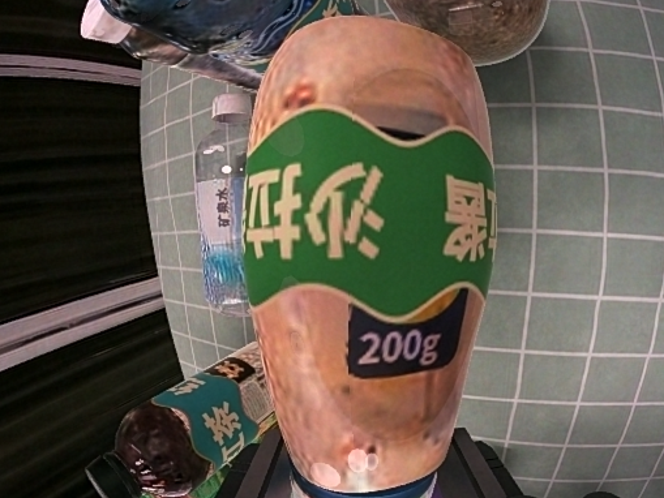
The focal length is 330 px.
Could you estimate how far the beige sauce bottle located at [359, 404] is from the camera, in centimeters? around 6.5 cm
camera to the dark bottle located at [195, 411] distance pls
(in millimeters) around 168 mm
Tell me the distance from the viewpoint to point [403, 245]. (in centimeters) around 6.2 cm
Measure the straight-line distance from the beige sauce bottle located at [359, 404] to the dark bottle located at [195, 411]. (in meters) around 0.148 m
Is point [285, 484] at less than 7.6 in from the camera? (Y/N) Y
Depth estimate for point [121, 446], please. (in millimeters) around 137 mm
